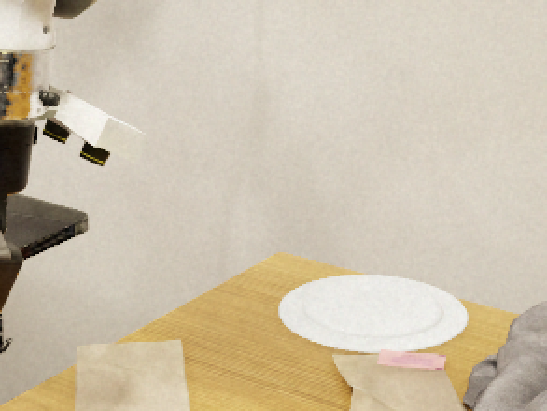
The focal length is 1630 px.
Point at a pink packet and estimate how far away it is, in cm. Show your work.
Location: (406, 363)
Opposite edges: (379, 357), (443, 362)
Size in pixels = √((443 − 379)² + (362 − 357)²) = 64 px
Actual size ≈ 6.0 cm
Depth = focal length × actual size / size in pixels = 1630 × 6.0 / 64 = 152.8 cm
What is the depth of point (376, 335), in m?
1.589
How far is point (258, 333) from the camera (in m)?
1.620
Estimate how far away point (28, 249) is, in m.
1.730
